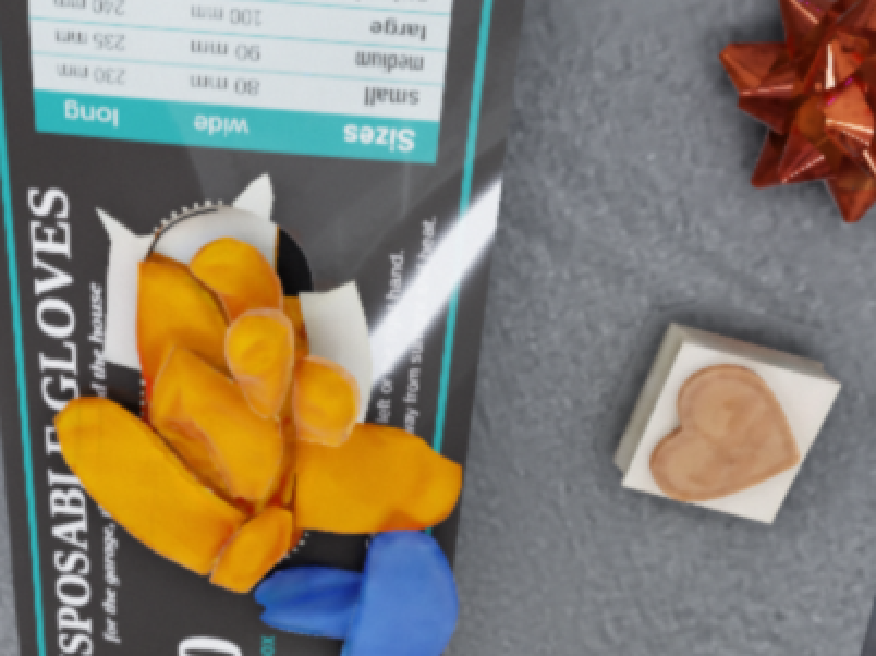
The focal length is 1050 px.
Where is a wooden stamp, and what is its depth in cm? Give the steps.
Position in the image: (718, 447)
Opposite edges: (636, 401), (810, 447)
Apparent size = sqrt((810 - 636)^2 + (447 - 401)^2) = 180 px
Real size ≈ 5.4 cm
Depth = focal length * real size / apparent size = 1050 * 5.4 / 180 = 31.5 cm
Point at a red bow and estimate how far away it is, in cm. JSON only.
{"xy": [822, 103], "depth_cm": 27.1}
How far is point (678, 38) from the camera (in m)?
0.294
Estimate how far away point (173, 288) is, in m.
0.258
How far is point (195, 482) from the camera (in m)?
0.279
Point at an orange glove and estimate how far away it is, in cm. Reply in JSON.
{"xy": [290, 428], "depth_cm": 27.2}
